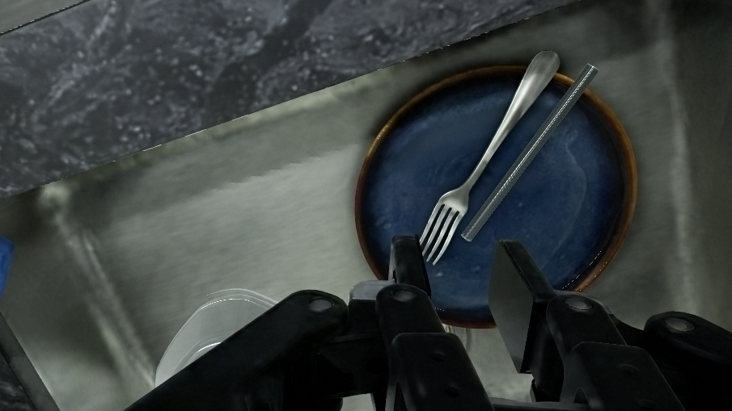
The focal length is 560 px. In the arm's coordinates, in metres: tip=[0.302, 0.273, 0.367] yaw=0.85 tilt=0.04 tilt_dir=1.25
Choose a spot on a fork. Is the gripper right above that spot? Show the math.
Fork: pixel (551, 60)
Spot straight below the gripper: (379, 111)
Offset right in the picture ≈ 0.121 m
Offset up in the picture ≈ 0.046 m
Picture right, in the arm's axes = (cos(yaw), sin(yaw)) = (cos(0.85), sin(0.85)) = (0.660, 0.751)
Picture up, in the arm's axes = (-sin(yaw), cos(yaw)) = (-0.751, 0.660)
Move = offset right * picture right + offset up * picture up = 0.121 * (0.660, 0.751) + 0.046 * (-0.751, 0.660) = (0.045, 0.121) m
New position = tip + move = (0.302, 0.273) + (0.045, 0.121) = (0.347, 0.394) m
Length of the move = sqrt(0.045^2 + 0.121^2) = 0.129 m
Lined up (within 0.02 m)? 0.129 >= 0.02, so no
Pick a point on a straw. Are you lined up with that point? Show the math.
Straw: pixel (505, 186)
Spot straight below the gripper: (379, 111)
Offset right in the picture ≈ 0.102 m
Offset up in the picture ≈ -0.051 m
Picture right, in the arm's axes = (cos(yaw), sin(yaw)) = (cos(0.85), sin(0.85)) = (0.660, 0.751)
Picture up, in the arm's axes = (-sin(yaw), cos(yaw)) = (-0.751, 0.660)
Move = offset right * picture right + offset up * picture up = 0.102 * (0.660, 0.751) + (-0.051) * (-0.751, 0.660) = (0.106, 0.043) m
New position = tip + move = (0.302, 0.273) + (0.106, 0.043) = (0.408, 0.316) m
Length of the move = sqrt(0.106^2 + 0.043^2) = 0.114 m
Lined up (within 0.02 m)? 0.114 >= 0.02, so no
